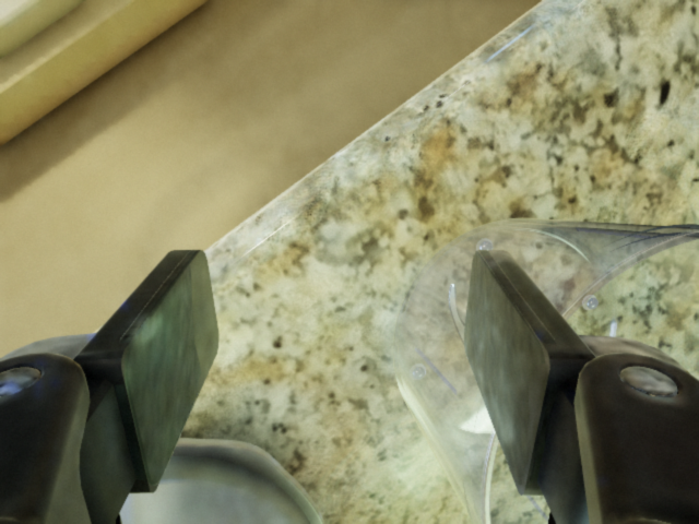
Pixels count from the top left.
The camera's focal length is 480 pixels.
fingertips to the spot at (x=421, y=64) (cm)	right by 5, up by 4, forward by 28
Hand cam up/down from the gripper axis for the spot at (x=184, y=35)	up
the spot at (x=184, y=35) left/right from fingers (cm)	left by 10
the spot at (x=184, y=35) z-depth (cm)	31
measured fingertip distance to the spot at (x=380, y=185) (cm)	12
